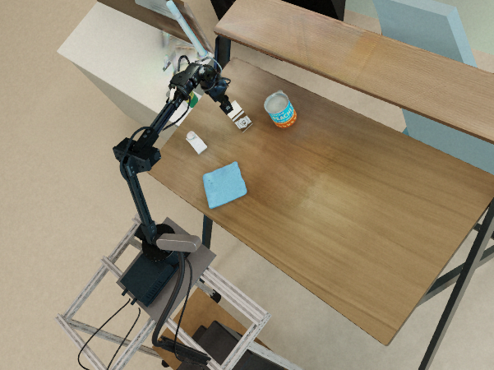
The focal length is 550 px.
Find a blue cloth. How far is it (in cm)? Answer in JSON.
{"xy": [223, 188], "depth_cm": 149.3}
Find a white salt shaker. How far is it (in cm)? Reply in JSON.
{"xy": [200, 144], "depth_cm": 157.0}
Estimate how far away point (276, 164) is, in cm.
146.1
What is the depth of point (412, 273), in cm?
118.7
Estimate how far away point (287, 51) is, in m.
1.48
